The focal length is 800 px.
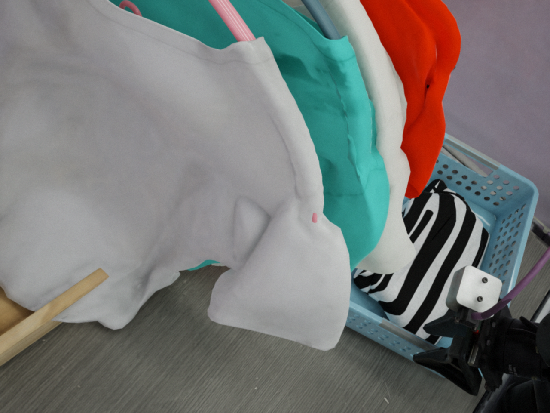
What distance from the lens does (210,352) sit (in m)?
0.935

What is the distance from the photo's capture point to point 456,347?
2.626 ft

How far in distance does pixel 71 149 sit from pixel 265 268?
27.2 cm

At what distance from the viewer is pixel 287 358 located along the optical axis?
961 millimetres

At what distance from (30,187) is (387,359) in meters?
0.476

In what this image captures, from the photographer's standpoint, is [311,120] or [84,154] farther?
[84,154]

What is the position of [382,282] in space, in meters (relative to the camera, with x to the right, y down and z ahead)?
(0.133, 0.094, 0.997)

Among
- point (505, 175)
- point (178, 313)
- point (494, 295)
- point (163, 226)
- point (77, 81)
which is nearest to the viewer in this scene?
point (77, 81)

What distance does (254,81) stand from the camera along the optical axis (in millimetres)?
541

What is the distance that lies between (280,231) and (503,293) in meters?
0.484

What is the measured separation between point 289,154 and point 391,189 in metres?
0.150

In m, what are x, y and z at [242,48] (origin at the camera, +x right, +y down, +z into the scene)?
(-0.021, -0.103, 0.526)

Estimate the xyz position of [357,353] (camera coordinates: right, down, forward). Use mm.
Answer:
(102, 181, 992)

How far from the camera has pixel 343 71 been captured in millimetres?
574

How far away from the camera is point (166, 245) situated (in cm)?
84.1

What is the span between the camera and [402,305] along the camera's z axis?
997mm

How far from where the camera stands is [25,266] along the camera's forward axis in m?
0.860

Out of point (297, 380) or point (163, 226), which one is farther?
point (297, 380)

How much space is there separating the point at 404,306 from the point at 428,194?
0.560 feet

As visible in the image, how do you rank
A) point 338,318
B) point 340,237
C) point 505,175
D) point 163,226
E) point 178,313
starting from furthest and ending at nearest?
point 505,175, point 178,313, point 163,226, point 338,318, point 340,237

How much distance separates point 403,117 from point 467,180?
49.3 centimetres

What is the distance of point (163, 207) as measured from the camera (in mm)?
802

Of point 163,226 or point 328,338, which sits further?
point 163,226
